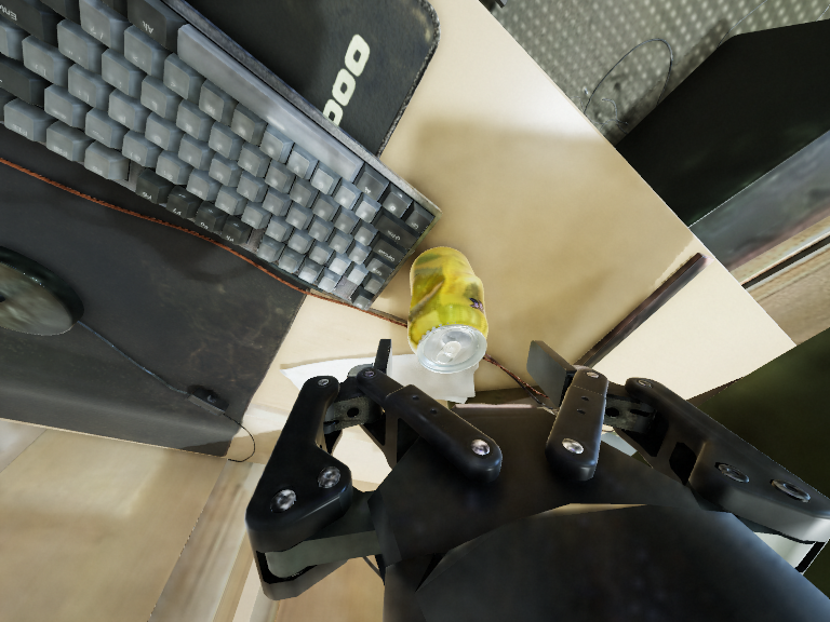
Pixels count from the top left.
How far is the spot at (375,170) displaced vertically from the end effector's aim, in the end effector frame? 11.9 cm up
What lateral and vertical jog brings the TCP onto the line toward the yellow soda can? 0.0 cm to the left / 0.4 cm up
What is the distance that the fingertips are from the black desk mat @ (170,329)? 38.7 cm
How far is the yellow soda can in front of your fingers, counting only the direction they point? 1.5 cm
how much left or right till im lined up with the spot at (375,170) 5.9 cm to the left
Determine the lateral and vertical displacement of the end effector required to align it with the spot at (9,94) in the end effector's frame. 28.4 cm to the left / 15.5 cm up
How far away along the pointing direction is the spot at (9,94) from the gripper fingertips? 4.6 cm
